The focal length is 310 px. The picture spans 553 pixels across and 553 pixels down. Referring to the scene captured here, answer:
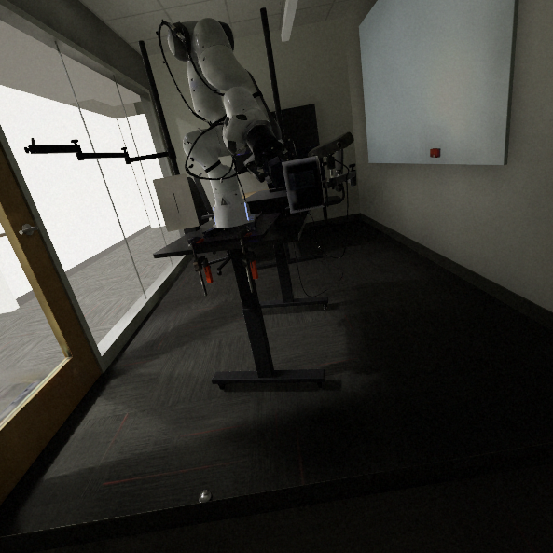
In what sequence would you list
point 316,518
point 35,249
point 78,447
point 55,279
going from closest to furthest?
point 316,518
point 78,447
point 35,249
point 55,279

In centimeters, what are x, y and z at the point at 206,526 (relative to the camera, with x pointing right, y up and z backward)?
(-24.1, -85.6, -108.0)

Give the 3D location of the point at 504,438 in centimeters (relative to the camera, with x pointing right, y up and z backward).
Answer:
(85.9, -60.9, -117.5)

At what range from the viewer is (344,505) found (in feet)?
3.481

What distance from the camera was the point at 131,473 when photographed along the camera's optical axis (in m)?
1.328

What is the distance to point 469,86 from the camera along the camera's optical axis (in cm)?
191.4

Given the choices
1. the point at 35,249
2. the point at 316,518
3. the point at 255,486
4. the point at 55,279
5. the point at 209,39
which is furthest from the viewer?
the point at 55,279

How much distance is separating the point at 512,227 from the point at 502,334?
63.8 centimetres

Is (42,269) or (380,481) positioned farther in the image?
(42,269)

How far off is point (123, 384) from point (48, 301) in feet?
2.143

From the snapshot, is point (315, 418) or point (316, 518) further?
point (315, 418)

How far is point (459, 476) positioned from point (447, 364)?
626 mm

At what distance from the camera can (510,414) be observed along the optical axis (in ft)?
4.146

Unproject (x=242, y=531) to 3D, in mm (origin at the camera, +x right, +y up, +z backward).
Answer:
(-112, -844, -1046)

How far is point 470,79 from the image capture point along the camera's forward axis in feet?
6.215

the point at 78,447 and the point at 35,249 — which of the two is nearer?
the point at 78,447

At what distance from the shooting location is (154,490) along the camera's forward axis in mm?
1235

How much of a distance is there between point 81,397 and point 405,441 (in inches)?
70.30

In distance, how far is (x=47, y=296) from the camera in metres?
1.723

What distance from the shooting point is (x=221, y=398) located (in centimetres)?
165.3

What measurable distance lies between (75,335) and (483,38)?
2962 mm

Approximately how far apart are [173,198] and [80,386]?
1.715 meters

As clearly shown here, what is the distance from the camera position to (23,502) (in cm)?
129.4
